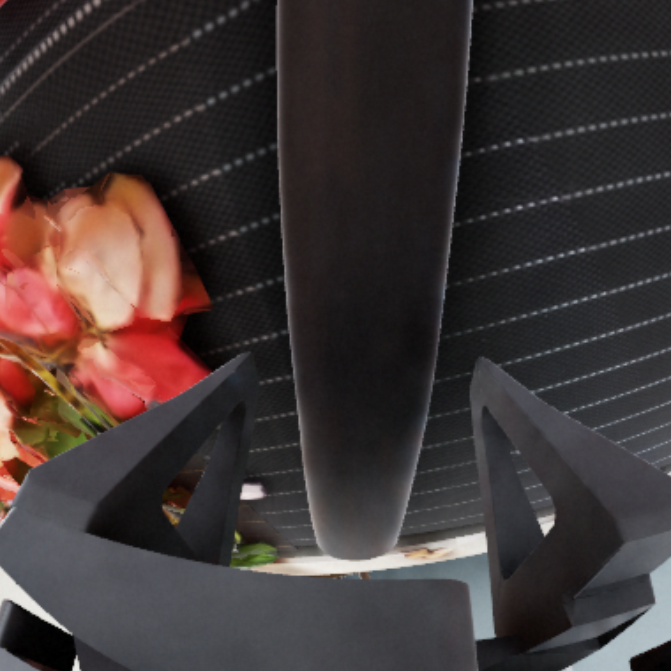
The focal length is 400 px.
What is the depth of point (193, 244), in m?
0.12
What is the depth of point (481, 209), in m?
0.12
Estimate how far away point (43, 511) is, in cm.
4.1
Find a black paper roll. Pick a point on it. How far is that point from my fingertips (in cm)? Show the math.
Where the fingertips would meet: pixel (364, 372), depth: about 12.0 cm
Black paper roll: pixel (350, 66), depth: about 6.9 cm
Ahead = object depth - fingertip depth = 6.9 - 12.0 = -5.1 cm
Right of the fingertips: about -0.2 cm
Down from the fingertips: about -6.6 cm
Total distance = sqrt(ahead^2 + right^2 + down^2) = sqrt((-5.1)^2 + (-0.2)^2 + (-6.6)^2) = 8.3 cm
